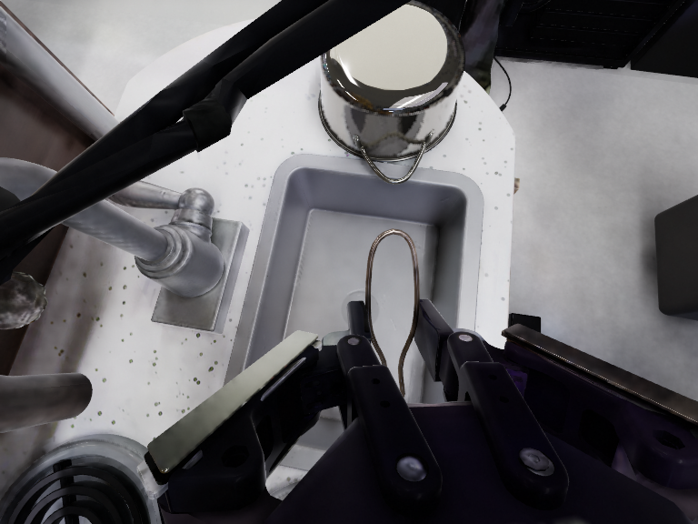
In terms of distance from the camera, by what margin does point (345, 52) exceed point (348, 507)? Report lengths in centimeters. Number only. 20.4
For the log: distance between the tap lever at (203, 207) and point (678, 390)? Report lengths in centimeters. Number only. 105.2
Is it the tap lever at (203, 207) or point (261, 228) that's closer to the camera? tap lever at (203, 207)
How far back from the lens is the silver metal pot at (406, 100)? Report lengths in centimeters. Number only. 25.8
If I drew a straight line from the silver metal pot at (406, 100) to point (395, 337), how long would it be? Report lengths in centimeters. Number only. 21.0
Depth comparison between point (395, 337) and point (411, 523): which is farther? point (395, 337)
